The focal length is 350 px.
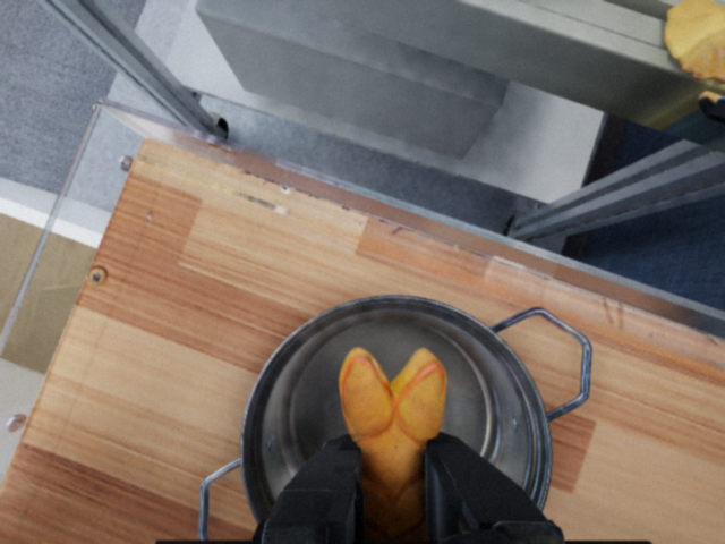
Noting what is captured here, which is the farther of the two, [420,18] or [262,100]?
[262,100]

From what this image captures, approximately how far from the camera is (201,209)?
0.501ft

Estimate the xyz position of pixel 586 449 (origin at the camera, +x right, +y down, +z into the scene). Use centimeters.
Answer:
(9.2, 7.3, 14.5)

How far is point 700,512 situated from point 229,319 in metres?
0.210

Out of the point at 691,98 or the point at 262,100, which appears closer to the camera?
the point at 691,98

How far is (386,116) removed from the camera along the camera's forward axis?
0.469 m

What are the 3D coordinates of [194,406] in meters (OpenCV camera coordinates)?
(-0.071, 0.057, 0.148)

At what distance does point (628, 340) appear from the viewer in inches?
5.80

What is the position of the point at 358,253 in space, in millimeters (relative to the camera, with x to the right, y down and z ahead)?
(-2, -8, 151)

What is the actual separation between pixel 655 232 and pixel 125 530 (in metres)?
0.633

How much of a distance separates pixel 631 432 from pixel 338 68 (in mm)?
415

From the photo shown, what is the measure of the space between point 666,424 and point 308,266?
0.533 ft

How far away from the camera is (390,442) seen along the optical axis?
0.329 ft

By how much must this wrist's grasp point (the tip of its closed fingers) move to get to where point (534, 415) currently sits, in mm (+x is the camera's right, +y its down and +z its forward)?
(49, -13, 9)

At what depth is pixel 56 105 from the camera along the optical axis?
0.741 m

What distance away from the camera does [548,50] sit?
0.557ft

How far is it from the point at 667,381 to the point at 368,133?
1.568 ft

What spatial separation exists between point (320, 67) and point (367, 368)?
0.406 meters

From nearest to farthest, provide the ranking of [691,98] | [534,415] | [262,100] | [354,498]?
[354,498]
[534,415]
[691,98]
[262,100]

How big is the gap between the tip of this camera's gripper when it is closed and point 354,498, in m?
0.039

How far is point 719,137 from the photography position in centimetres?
18.5

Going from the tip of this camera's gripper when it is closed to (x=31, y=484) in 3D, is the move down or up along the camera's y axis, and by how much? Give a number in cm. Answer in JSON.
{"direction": "down", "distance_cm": 2.8}

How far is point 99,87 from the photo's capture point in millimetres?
742

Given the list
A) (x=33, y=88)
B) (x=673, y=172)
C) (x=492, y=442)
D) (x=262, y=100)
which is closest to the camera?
(x=492, y=442)

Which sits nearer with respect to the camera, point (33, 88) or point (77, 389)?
point (77, 389)

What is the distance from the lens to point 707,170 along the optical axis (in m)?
0.267

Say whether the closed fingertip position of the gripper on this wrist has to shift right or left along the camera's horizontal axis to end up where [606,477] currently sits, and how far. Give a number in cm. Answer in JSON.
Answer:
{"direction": "right", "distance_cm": 9.1}
